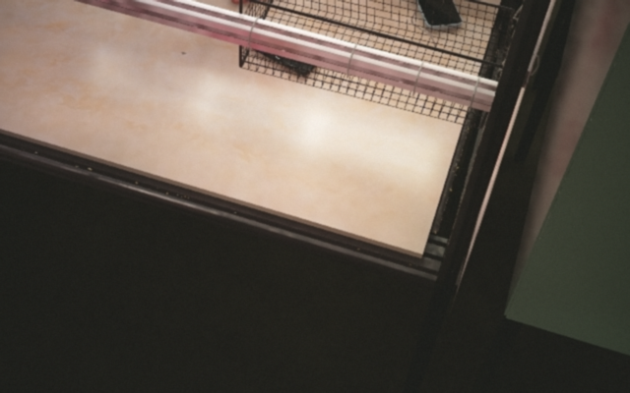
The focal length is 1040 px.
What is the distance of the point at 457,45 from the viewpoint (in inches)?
78.84

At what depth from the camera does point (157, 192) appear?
5.746 feet

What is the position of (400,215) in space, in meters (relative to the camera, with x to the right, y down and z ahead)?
(0.143, 0.032, 1.736)

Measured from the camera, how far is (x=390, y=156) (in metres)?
1.81

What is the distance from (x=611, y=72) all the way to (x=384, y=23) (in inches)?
33.12

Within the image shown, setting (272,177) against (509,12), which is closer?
(272,177)

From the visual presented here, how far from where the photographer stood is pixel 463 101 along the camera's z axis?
1.35 meters

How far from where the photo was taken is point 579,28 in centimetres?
185.6

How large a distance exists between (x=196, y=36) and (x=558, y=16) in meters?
1.23

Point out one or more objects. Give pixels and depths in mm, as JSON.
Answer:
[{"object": "black wire basket", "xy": [373, 32], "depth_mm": 1345}]

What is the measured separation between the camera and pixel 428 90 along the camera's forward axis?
1.35m

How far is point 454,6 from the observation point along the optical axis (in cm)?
205.4

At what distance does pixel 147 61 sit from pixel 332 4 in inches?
15.44

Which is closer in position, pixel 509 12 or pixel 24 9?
pixel 24 9

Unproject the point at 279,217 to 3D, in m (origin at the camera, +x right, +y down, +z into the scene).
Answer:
(-0.060, 0.035, 1.728)

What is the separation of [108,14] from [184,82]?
0.23 meters

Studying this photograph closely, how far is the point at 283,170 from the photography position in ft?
5.83

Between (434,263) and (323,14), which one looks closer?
(434,263)
